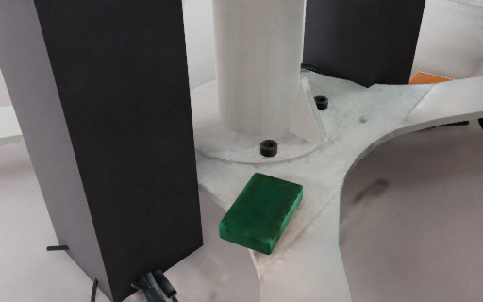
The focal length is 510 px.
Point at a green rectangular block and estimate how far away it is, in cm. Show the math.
Position in the image: (282, 197)
Endpoints: (236, 197), (286, 226)
Apparent span = √((286 − 236)² + (226 − 197)²) = 58 px
Real span ≈ 6.6 cm
Distance from the camera = focal length × real span ÷ apparent span = 510 × 6.6 ÷ 58 = 58.0 cm
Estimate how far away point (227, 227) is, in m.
0.55
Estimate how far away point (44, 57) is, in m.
0.42
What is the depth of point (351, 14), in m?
0.79
